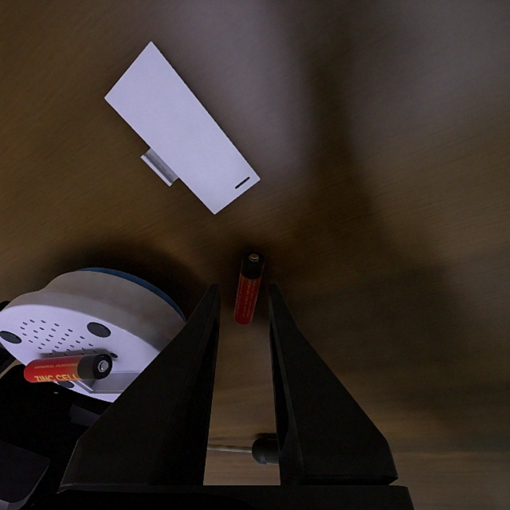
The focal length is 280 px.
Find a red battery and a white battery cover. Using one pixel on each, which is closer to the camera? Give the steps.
Red battery: pixel (243, 299), depth ≈ 13.4 cm
White battery cover: pixel (198, 158), depth ≈ 10.1 cm
Comparison: 10.1 < 13.4
Closer to the camera: white battery cover
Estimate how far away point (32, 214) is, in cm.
13.3
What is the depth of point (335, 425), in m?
0.063
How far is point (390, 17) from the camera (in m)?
0.073
